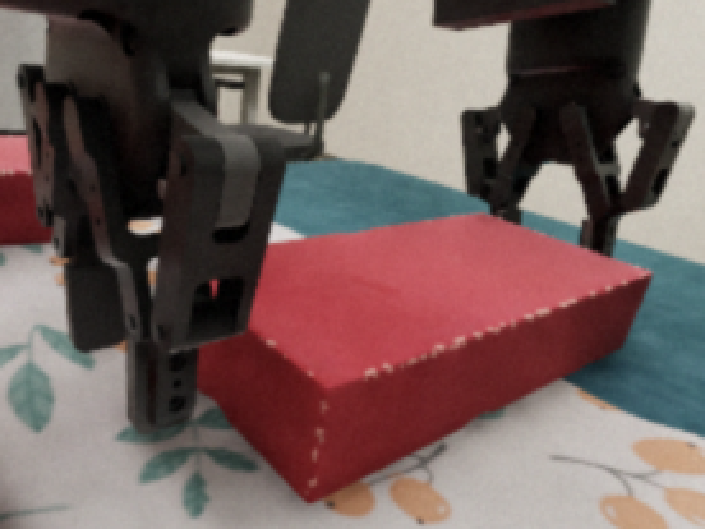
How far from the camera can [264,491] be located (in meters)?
0.19

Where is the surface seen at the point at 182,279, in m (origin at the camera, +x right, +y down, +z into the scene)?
(-0.041, 0.004, 0.131)

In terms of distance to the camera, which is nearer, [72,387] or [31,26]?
[72,387]

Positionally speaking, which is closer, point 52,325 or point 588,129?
point 52,325

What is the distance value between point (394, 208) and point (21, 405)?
0.43m

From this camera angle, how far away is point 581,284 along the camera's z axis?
0.29m

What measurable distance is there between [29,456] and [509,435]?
19.0 cm

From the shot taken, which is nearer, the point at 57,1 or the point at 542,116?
the point at 57,1

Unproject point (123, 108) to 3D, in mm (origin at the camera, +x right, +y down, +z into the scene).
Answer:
(-59, -39, 141)

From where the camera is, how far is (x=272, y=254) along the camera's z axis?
0.865 ft

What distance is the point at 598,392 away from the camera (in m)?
0.29

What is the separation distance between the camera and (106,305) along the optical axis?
215 millimetres

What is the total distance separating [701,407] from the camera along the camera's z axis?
0.976 feet

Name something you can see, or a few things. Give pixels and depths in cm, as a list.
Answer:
- red block (328, 348): 18.7 cm

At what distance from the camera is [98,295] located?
8.31 inches

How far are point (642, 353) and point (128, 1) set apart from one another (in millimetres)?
330

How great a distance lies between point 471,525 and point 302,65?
203.1cm

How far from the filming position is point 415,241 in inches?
12.41
